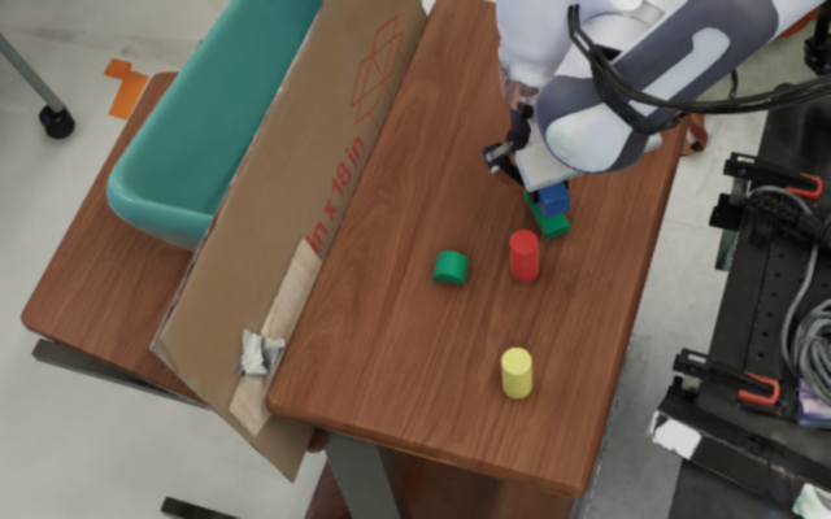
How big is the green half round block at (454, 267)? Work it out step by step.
Physical span ~ 3.6 cm
Endpoints: (435, 264), (467, 270)
Apparent span = sqrt((467 - 435)**2 + (270 - 264)**2) = 33 px
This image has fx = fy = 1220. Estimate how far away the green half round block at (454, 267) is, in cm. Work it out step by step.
Distance from the camera = focal length * physical span / apparent span = 1220 * 3.6 / 33 = 133.1 cm
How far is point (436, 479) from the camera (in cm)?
197.0
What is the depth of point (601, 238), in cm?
135.4
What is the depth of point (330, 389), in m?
1.290
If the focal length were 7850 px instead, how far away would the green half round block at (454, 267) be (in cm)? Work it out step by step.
Distance from the camera = focal length * physical span / apparent span = 7850 * 3.6 / 33 = 856.4 cm
